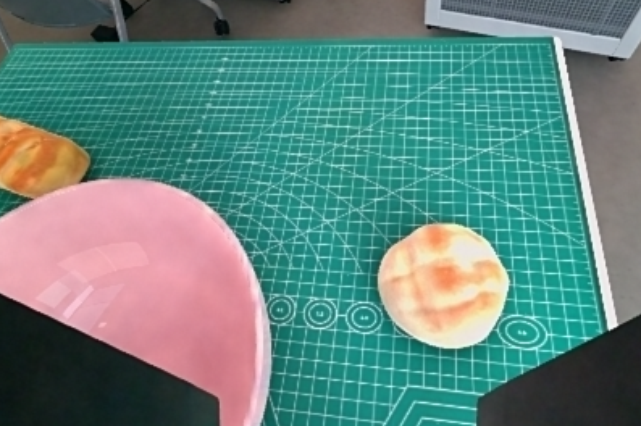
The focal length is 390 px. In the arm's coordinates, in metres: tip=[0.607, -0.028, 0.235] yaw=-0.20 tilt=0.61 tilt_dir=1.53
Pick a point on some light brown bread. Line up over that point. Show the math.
Light brown bread: pixel (427, 300)
Where the gripper would land: (385, 403)
Gap right in the image ≈ 0.028 m
Gap up in the image ≈ 0.053 m
Image right, in the arm's axes = (cos(yaw), sin(yaw)) = (cos(-0.20), sin(-0.20)) = (0.980, -0.199)
Image up, in the arm's axes = (-sin(yaw), cos(yaw)) = (0.199, 0.980)
Move = gap right * image right + gap up * image up = 0.028 * (0.980, -0.199) + 0.053 * (0.199, 0.980) = (0.038, 0.046) m
Target = tip + move = (0.607, -0.028) + (0.038, 0.046) = (0.645, 0.018) m
Length of the move = sqrt(0.038^2 + 0.046^2) = 0.060 m
Lined up before moving (within 0.02 m)? 0.060 >= 0.02, so no
